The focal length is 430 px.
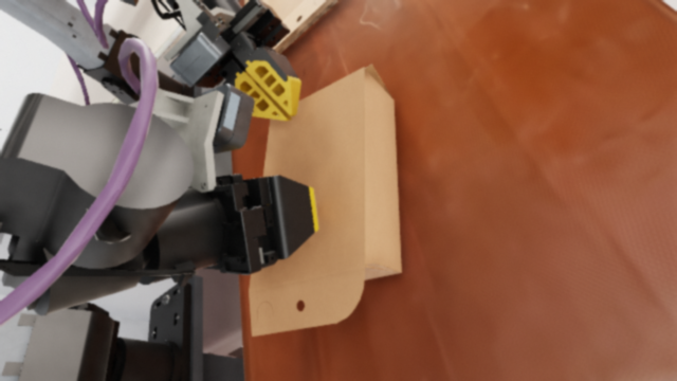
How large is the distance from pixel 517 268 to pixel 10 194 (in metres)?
0.284

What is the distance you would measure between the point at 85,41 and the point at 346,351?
54.3 cm

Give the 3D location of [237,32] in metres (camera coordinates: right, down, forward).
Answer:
(-0.094, -0.147, 0.398)

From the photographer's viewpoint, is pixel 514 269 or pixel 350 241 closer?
pixel 514 269

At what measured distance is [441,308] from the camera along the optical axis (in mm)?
315

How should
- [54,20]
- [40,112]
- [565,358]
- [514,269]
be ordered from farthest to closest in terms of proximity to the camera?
1. [54,20]
2. [514,269]
3. [565,358]
4. [40,112]

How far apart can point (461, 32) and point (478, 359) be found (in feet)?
0.955

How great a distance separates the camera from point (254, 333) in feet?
1.198

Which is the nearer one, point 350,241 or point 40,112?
point 40,112

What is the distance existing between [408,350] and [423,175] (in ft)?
0.474

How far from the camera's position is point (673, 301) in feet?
0.759

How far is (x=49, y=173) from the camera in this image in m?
0.166

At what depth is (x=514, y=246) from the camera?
29.8 cm

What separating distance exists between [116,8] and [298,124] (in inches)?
48.89

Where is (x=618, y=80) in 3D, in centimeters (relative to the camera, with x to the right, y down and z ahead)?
(19.2, -7.5, 29.5)

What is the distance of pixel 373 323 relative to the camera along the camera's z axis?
13.69 inches

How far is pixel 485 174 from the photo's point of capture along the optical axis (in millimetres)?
334

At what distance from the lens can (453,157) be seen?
0.360 metres

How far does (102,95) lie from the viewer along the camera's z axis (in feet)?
3.442

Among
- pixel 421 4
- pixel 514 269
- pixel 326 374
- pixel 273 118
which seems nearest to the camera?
pixel 514 269

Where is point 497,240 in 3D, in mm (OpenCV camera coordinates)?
(114, 36, 307)

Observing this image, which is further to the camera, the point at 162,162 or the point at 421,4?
the point at 421,4

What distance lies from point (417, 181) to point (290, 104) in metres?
0.145
